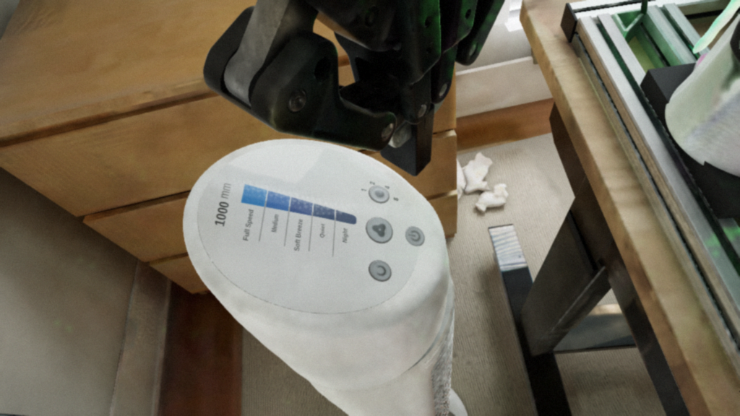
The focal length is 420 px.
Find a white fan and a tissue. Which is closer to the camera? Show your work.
White fan: pixel (308, 211), depth ≈ 22.0 cm
Tissue: pixel (478, 168), depth ≈ 135.6 cm
Compare the depths: 22.0 < 135.6
Closer to the camera: white fan
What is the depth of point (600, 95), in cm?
49.7
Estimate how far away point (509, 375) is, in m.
1.055
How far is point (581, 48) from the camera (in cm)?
53.0
